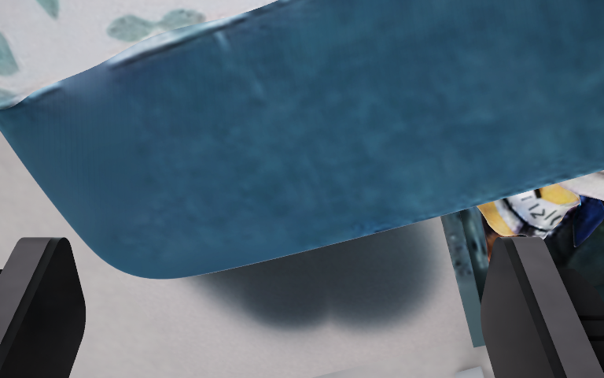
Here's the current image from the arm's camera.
Query: is point [10, 261] more distant from the lens than point [474, 225]
Return a boolean.
Result: False
Query: How far is point [482, 341] away from point [539, 315]? I need it in mm.
Result: 1123
Query: How far into the scene is point [498, 376], counting from the camera? I need it in mm.
Result: 115
Query: In terms of depth, which comes first from the camera: point [482, 341] or point [547, 313]?
Result: point [547, 313]
Query: What's the z-distance of point [580, 301] from the camera? I need it in mm.
Result: 107
Query: what's the real distance point [498, 376] to point [580, 301]
I need it in mm.
Result: 19
